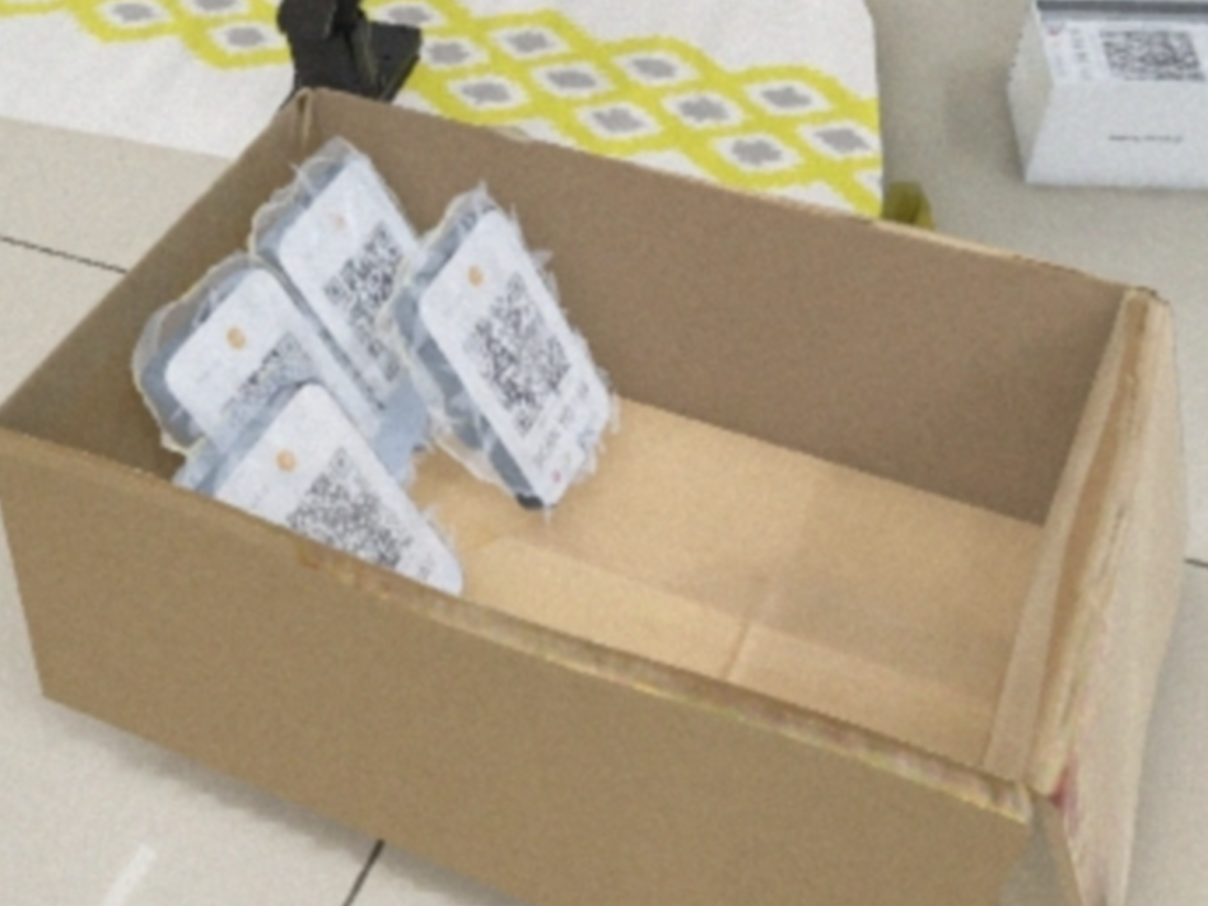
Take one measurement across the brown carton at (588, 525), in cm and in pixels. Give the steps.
Actual size ≈ 37.8 cm
Endpoints: (494, 888), (679, 175)
Size in the image = sqrt((679 - 494)^2 + (888 - 175)^2) = 737 px
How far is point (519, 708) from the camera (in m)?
0.50
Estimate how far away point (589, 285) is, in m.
0.73
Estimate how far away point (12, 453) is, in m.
0.54
